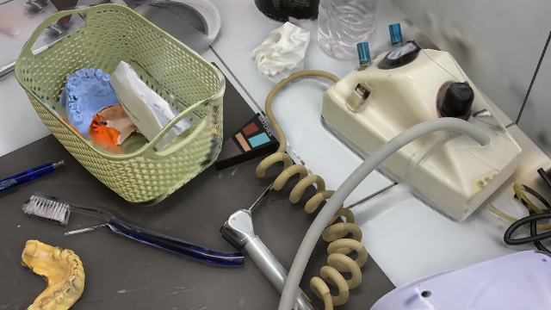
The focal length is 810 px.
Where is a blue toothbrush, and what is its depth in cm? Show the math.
Position in the image: (53, 210)
Edge pixels: (27, 201), (244, 263)
Span in pixels = sqrt((244 - 27)**2 + (263 - 201)**2) = 226 px
Real span ~ 19.5 cm
Distance = focal length * real span / span in pixels = 810 * 19.5 / 226 = 69.9 cm
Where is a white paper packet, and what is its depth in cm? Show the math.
Position in the image: (132, 101)
Edge pixels: (125, 111), (149, 87)
Span in pixels = sqrt((149 - 125)**2 + (111 - 87)**2) = 34 px
Real span ~ 3.0 cm
Distance = focal length * real span / span in pixels = 810 * 3.0 / 34 = 71.5 cm
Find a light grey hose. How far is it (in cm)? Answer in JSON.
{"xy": [311, 241], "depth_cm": 64.0}
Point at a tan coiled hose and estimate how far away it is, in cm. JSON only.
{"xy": [338, 245], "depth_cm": 64.5}
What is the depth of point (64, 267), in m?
0.653
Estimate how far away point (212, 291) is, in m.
0.652
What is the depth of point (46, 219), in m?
0.689
